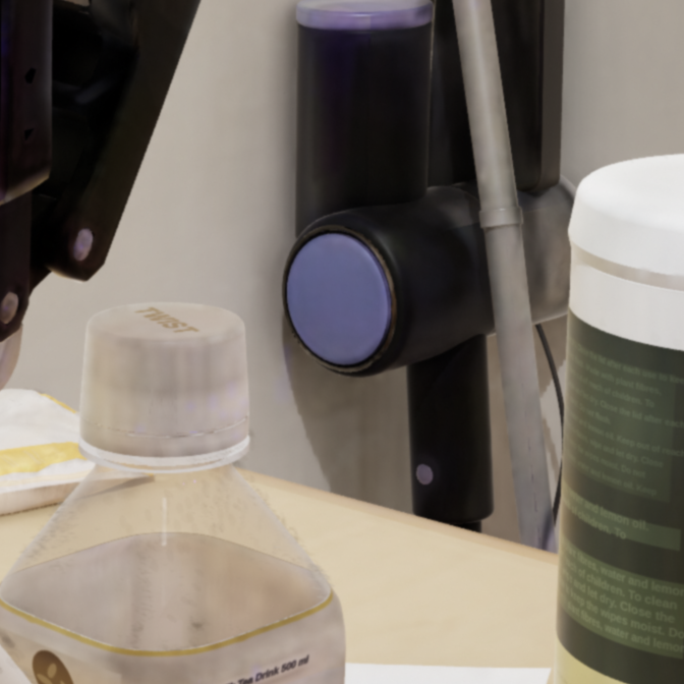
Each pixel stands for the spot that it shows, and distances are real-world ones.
Prompt: dist the spot at pixel (418, 113) to the spot at pixel (36, 8)?
Response: Roughly 4.3 feet.

Prompt: Report the depth value at the spot at pixel (36, 8).
Response: Roughly 1.3 feet.

Prompt: Measure the straight-line distance from the spot at pixel (498, 418) to the spot at pixel (277, 44).
Response: Roughly 1.1 feet.

